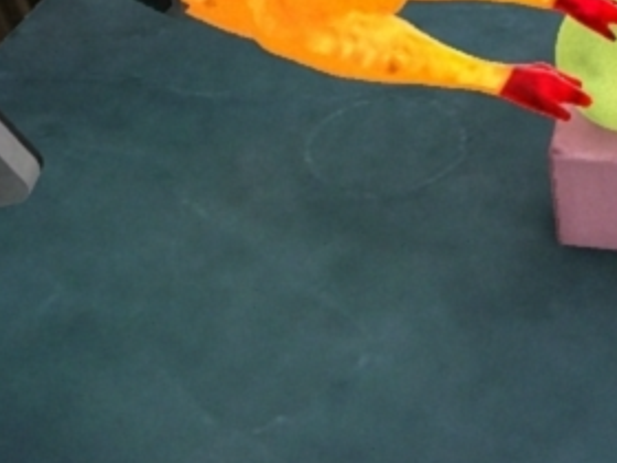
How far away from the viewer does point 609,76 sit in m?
0.443

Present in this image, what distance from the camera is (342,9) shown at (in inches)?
15.64

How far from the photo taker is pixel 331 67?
0.406 m

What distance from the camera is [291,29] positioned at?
0.405 m

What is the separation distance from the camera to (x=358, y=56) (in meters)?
0.397

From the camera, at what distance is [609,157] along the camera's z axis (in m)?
0.475

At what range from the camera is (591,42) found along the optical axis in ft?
1.461

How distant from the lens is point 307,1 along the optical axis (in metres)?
0.398

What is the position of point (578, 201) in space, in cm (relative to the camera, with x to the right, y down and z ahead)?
(12.2, -1.3, 50.5)

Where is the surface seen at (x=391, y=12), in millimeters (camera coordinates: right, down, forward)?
(30, -81, 413)

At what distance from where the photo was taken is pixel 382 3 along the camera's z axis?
40.1 cm
